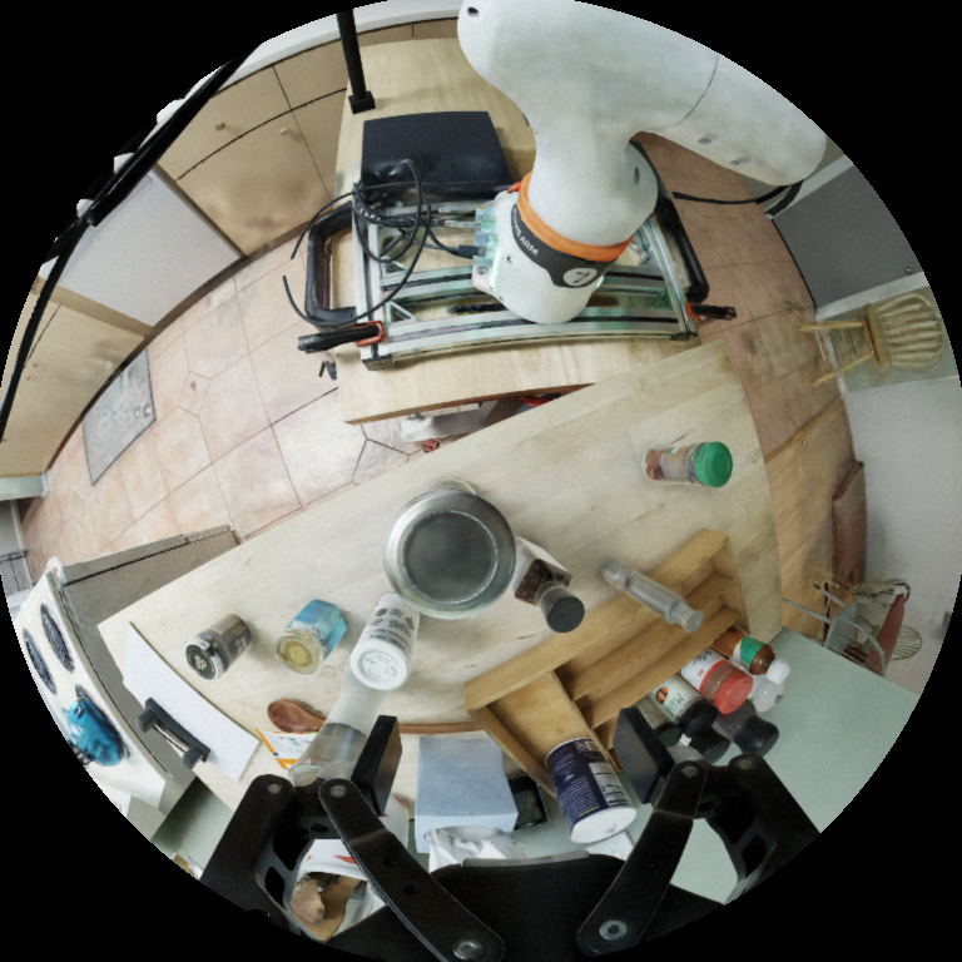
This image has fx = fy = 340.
Horizontal alignment with the canister at pixel (591,788) requires moving which way, left or right?
Answer: right
How much more must the gripper move forward for its fingers to be level with the white salt container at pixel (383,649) (meters)?
Answer: 0.118 meters
In this picture, the white salt container is left of the gripper or right?
Answer: left
Describe the move, relative to the hand, that would put the fingertips at the dark small bottle at pixel (535,584). Answer in meters.
Answer: right by 0.031 meters / up by 0.019 meters / forward by 0.131 meters
How far must I translate sideways so my jaws align with the spice jar at pixel (703,667) (meters)?
Answer: right by 0.266 meters
Where do I need to move, side to side and up and down, to be pointing at the blue tissue box at pixel (445,789) (meters)?
Answer: left by 0.051 meters / down by 0.247 meters
Should you shift left or right to be lined up with pixel (530,439)?
Answer: right
Is the gripper more to the left than pixel (291,566) is?
Answer: no
